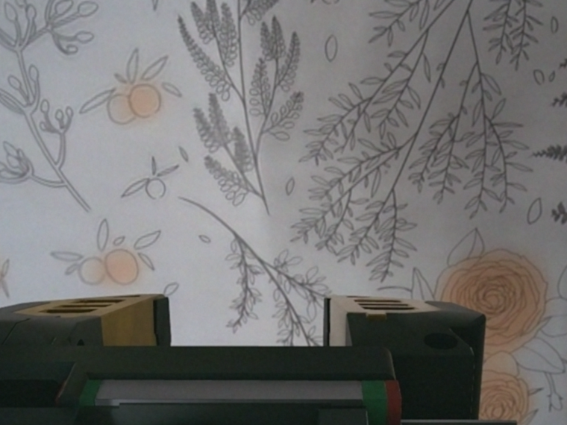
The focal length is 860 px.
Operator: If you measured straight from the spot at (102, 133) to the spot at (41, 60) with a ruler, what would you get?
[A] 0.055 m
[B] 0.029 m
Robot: B
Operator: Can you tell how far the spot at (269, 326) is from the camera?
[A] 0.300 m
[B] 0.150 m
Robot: A
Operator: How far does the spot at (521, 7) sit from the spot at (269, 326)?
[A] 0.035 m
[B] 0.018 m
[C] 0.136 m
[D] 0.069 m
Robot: C
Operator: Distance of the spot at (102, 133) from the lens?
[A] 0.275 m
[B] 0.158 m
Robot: A
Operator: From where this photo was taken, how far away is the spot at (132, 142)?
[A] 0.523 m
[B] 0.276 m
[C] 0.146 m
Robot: B
